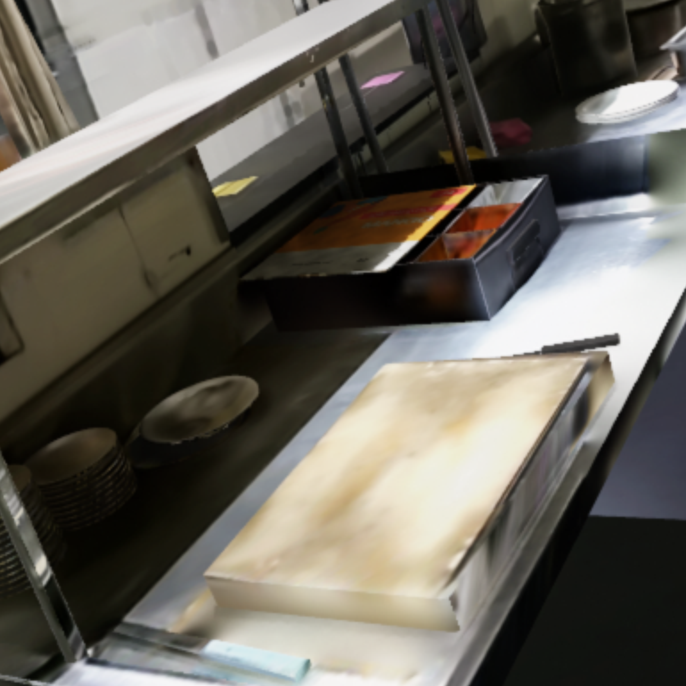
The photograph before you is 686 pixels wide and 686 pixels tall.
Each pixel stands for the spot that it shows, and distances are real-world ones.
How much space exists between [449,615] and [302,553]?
0.655 feet

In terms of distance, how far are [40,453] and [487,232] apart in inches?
28.84

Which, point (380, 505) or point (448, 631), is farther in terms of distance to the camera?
point (380, 505)

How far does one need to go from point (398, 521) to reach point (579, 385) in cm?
29.3

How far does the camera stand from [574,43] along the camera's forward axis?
8.460ft

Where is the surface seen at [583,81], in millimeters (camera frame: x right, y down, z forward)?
(582, -633, 2612)

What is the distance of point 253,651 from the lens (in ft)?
3.48

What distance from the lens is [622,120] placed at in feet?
7.58

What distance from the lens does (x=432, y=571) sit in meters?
1.04

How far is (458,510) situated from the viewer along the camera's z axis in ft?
3.65

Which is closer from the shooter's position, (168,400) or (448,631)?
(448,631)

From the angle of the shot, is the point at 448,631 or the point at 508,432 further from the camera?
the point at 508,432

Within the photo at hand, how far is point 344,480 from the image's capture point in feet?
4.08

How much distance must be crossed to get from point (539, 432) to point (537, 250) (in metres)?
0.61

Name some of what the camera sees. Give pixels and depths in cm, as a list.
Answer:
- black box (335,294): 172.8 cm
- small dish (173,417): 163.2 cm
- cream cutting board (421,458): 123.1 cm

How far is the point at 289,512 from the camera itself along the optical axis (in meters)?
1.22

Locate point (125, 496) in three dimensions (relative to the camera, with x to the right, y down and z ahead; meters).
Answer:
(-0.289, 0.204, 1.438)

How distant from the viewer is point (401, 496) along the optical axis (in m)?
1.17
